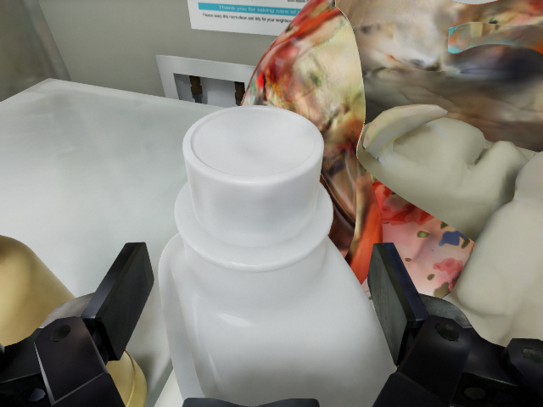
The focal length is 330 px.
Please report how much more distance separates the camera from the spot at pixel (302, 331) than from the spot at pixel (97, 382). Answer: 5.3 cm.
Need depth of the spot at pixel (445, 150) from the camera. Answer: 33.6 cm.
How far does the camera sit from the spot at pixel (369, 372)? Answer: 12.2 cm.
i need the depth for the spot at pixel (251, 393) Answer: 11.2 cm.
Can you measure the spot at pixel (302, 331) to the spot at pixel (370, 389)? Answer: 3.2 cm.
